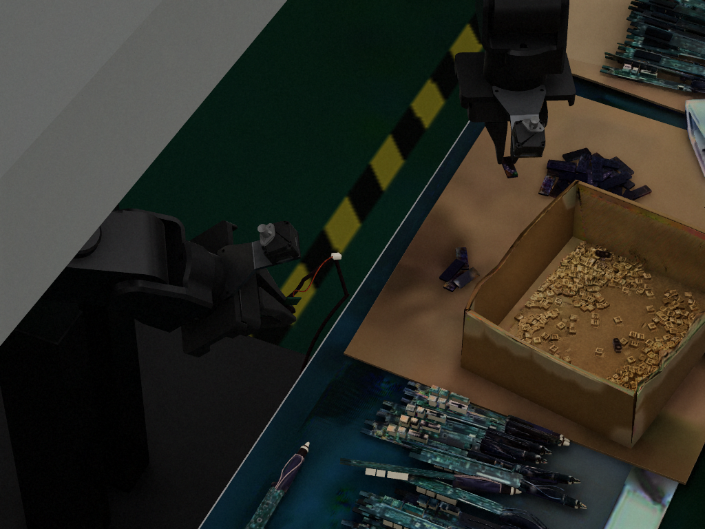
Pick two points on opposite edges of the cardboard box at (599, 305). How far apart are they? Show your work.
Physical size ~ 19.3 cm
Edges: (501, 259), (702, 355)
Size in pixels = sqrt((702 - 501)**2 + (355 - 259)**2) = 223 px
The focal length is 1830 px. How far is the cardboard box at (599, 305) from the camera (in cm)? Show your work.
Depth = focal length * physical size / size in pixels = 1830 * 19.3 / 223 = 158.4 cm
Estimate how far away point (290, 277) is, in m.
2.709
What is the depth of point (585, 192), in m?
1.677
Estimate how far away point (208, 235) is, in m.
1.548
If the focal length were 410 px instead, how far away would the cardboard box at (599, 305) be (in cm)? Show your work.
Depth = focal length * physical size / size in pixels = 410 * 19.3 / 223 = 35.5 cm
